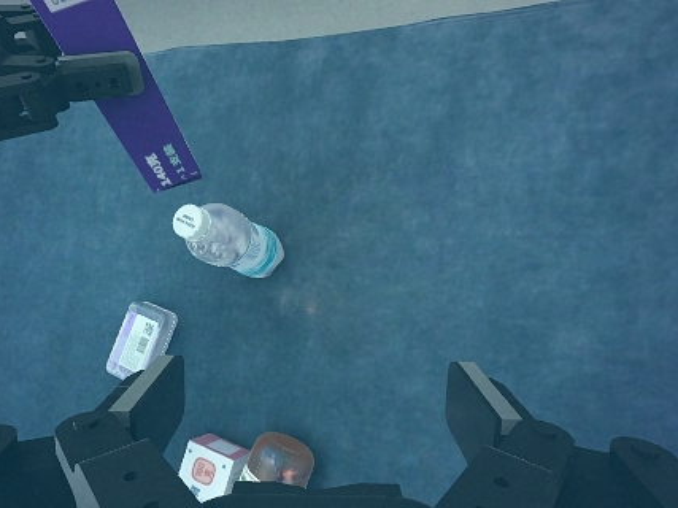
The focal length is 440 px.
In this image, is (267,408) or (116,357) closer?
(267,408)

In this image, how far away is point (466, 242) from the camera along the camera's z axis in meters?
0.480

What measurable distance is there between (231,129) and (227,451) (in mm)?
402

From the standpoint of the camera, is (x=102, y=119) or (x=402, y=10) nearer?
(x=102, y=119)

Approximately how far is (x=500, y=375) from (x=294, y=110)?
39.9 centimetres

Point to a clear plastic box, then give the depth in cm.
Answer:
[130,354], 53.2 cm

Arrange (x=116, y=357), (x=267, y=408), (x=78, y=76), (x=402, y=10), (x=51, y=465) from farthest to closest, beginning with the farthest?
1. (x=402, y=10)
2. (x=116, y=357)
3. (x=267, y=408)
4. (x=78, y=76)
5. (x=51, y=465)

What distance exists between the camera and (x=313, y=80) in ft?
1.867

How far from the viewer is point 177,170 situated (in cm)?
29.2

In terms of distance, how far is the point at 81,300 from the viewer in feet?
1.962

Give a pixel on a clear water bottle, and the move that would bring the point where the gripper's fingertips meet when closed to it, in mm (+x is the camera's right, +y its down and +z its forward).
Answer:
(232,240), offset (-93, -55, 263)

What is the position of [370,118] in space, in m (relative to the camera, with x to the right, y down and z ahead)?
(0.038, -0.166, 0.538)

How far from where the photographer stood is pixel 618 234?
44.4 cm

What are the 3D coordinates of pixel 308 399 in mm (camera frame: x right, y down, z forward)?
(-34, 163, 491)

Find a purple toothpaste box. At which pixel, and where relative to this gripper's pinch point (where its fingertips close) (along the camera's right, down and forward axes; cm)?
(157, 137), offset (-10.6, -11.5, 12.3)

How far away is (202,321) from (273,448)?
0.189 m

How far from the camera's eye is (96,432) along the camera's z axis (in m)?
0.091

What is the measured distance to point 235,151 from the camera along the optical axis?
0.579 metres

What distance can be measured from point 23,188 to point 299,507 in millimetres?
782

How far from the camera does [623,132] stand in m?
0.461
